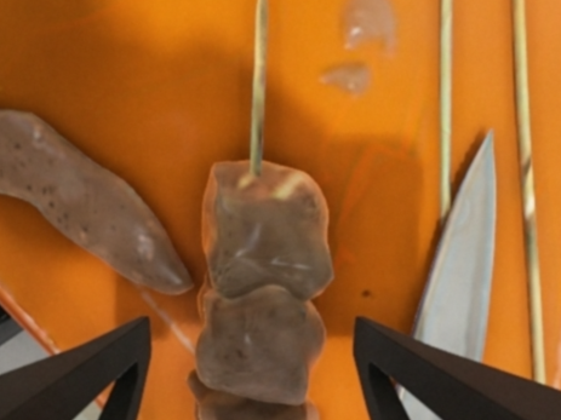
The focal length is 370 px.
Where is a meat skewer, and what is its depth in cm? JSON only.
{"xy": [263, 410], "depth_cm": 11.2}
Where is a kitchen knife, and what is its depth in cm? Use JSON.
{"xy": [463, 276], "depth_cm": 13.6}
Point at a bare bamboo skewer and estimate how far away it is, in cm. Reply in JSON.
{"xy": [526, 162], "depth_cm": 13.4}
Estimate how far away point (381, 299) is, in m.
0.14
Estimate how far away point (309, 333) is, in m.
0.11
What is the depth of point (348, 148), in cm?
13.8
